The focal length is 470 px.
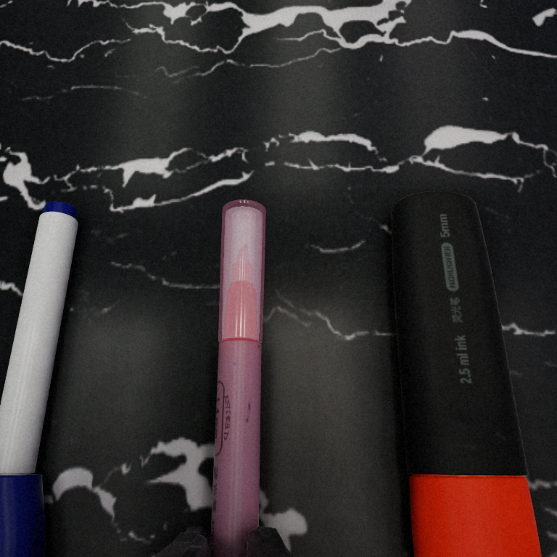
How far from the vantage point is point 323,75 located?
16.1 cm

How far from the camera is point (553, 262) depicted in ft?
0.454

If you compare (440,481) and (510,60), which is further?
(510,60)

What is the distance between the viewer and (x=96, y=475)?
4.67 inches

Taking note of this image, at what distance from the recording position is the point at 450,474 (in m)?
0.104

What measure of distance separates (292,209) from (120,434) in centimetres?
7.9

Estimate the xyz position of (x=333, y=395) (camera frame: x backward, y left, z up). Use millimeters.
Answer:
(-125, -15, -31)

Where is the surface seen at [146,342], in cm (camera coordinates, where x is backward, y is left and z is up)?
(-13.0, 3.7, -1.8)

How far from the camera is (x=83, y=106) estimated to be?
0.157 metres

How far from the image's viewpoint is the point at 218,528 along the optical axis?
4.11 inches

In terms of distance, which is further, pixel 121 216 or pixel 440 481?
pixel 121 216

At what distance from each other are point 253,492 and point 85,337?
62 millimetres

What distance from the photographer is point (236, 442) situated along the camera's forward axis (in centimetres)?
11.0

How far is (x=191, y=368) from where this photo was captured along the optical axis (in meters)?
0.128

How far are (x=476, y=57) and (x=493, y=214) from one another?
6.1 cm

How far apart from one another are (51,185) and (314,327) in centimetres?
9.3

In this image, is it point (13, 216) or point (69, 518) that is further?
point (13, 216)
